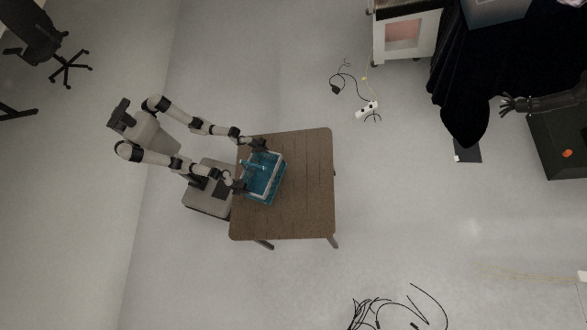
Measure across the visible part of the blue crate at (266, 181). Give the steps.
True span: about 25.1 cm
Edge pixels: (244, 169), (280, 180)
Apparent span = sqrt((280 - 244)^2 + (180 - 169)^2) = 38 px
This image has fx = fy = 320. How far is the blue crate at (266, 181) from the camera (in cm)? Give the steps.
Depth = focal length * true span / apparent span = 320 * 25.1 / 38 = 211.4 cm
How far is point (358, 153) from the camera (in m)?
2.770
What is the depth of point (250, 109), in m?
3.274
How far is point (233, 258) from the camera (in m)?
2.661
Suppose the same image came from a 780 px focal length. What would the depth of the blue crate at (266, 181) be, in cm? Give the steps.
Depth = focal length * true span / apparent span = 780 * 25.1 / 38 = 515.2 cm
